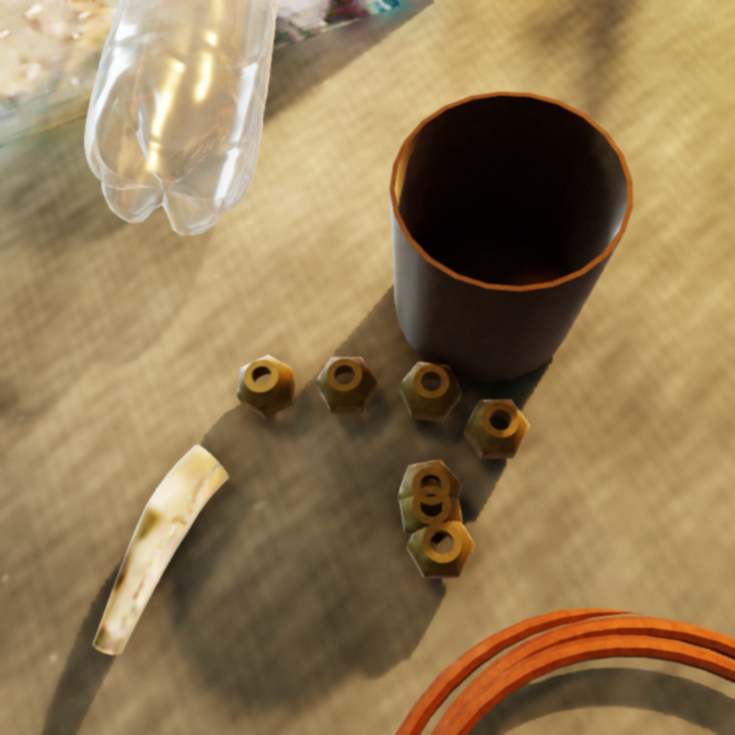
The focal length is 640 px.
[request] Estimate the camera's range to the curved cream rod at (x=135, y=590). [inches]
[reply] 8.0 inches
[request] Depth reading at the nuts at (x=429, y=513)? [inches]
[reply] 8.1 inches
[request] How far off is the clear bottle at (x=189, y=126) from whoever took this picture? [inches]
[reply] 8.5 inches
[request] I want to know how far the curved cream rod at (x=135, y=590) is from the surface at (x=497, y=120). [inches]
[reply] 7.4 inches
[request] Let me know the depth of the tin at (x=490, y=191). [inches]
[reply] 9.3 inches
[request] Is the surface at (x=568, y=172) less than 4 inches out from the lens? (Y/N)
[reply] N
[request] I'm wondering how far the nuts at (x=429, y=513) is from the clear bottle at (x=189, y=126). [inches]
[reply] 5.9 inches
